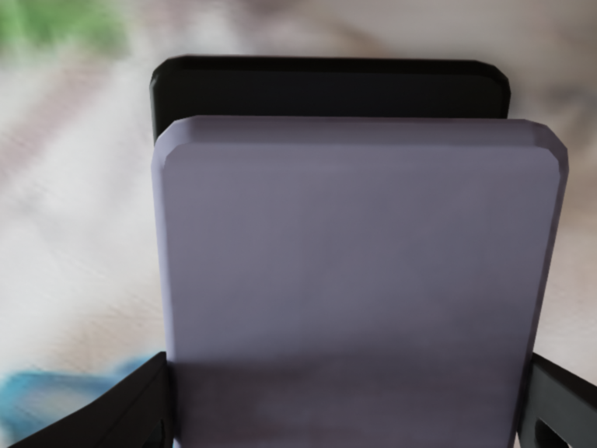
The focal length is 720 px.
(1) For pixel 417,170 and pixel 504,386, whose distance to the camera is larger?
Solution: pixel 504,386
(2) how far away is pixel 388,200 from the camera in this shot
In metres, please. Round it.
Solution: roughly 0.12 m
(3) what is distance of pixel 487,371 to the camera
In metres, please. Round it.
Solution: roughly 0.14 m
(4) Which one's further back, pixel 354,221 or pixel 253,83?
Solution: pixel 253,83
(5) Give the depth of pixel 74,443 relative to the camera. In metres, please. Round it.
Solution: roughly 0.10 m
